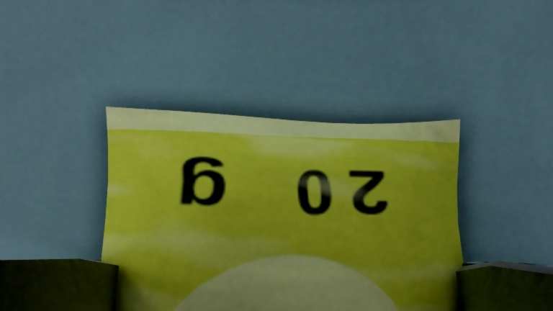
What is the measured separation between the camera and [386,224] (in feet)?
0.340

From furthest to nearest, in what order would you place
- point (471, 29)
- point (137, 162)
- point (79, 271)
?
point (471, 29) > point (137, 162) > point (79, 271)

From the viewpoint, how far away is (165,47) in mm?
131

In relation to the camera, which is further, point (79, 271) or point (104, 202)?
point (104, 202)

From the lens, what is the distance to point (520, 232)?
4.92 inches

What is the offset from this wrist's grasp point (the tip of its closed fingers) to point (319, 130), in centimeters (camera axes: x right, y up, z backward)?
(0.6, 2.2, -0.3)

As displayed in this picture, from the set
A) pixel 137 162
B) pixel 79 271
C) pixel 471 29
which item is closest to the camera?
pixel 79 271

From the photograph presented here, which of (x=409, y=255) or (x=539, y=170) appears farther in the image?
(x=539, y=170)

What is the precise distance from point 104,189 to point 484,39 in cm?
8.2

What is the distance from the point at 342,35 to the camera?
0.130 metres

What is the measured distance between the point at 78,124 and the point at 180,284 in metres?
0.047

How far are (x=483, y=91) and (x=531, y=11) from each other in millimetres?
19

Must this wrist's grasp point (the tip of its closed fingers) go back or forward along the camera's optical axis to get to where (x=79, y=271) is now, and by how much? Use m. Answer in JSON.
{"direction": "back", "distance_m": 0.026}

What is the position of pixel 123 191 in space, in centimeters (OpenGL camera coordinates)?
(-2.6, -0.6, -10.9)

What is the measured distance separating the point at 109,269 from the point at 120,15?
0.057 m

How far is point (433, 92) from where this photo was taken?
128 millimetres

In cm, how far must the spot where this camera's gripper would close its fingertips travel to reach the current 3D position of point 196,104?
3.8

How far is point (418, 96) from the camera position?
0.128 m

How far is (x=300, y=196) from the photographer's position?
104 millimetres

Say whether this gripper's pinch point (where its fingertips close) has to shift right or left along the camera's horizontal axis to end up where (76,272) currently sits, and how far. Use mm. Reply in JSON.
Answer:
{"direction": "left", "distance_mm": 28}

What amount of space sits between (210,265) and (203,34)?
0.052 metres

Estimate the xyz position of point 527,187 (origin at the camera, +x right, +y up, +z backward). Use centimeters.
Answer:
(4.9, -0.6, -12.6)

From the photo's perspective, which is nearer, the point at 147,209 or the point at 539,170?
the point at 147,209

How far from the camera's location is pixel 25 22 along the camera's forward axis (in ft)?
0.432

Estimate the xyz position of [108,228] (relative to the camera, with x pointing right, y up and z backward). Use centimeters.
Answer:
(-2.9, -1.3, -11.0)

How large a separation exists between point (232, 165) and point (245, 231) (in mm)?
11

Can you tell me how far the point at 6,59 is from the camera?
13.1cm
